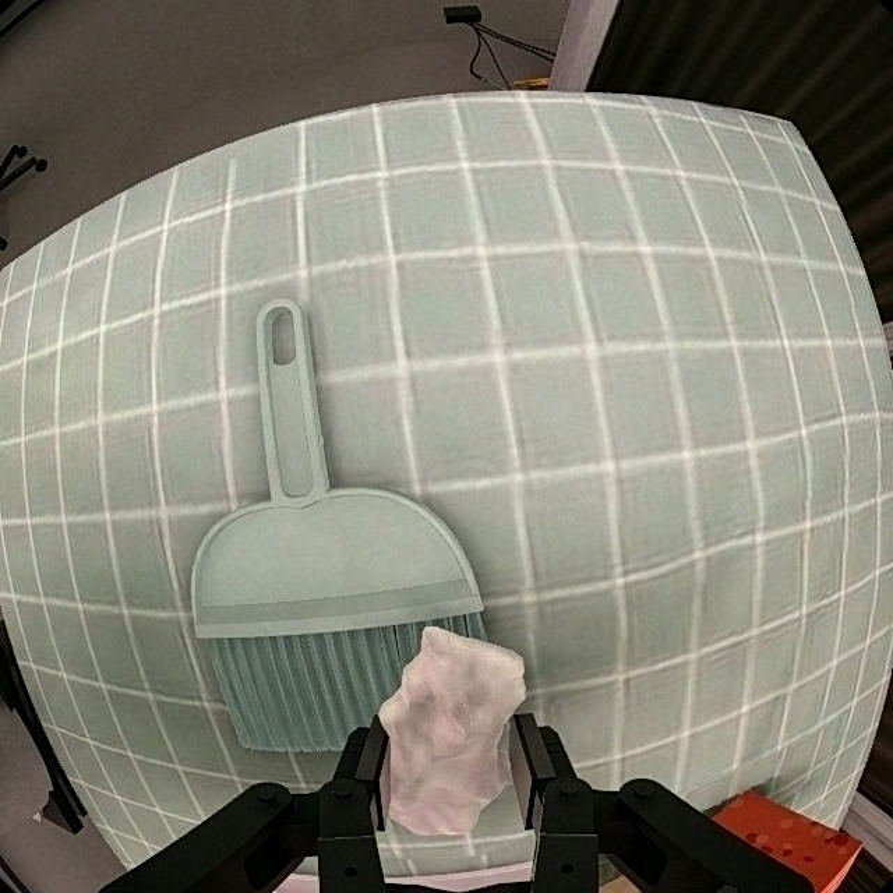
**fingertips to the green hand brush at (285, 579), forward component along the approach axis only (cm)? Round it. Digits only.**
4

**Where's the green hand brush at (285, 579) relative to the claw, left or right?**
left

